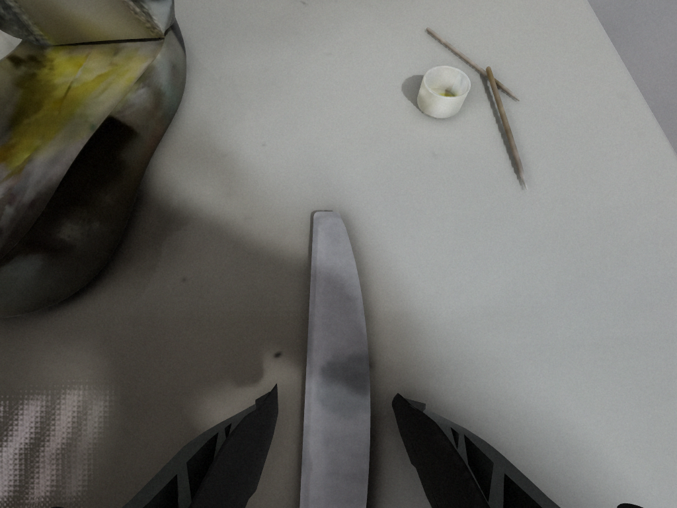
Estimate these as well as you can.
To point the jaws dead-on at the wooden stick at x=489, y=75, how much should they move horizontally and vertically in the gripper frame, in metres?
0.108 to the right and 0.185 up
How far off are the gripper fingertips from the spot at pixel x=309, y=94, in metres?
0.198
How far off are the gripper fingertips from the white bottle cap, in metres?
0.214
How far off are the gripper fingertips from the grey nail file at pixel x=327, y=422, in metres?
0.018
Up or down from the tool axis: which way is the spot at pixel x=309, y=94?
up
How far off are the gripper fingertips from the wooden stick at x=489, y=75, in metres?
0.237
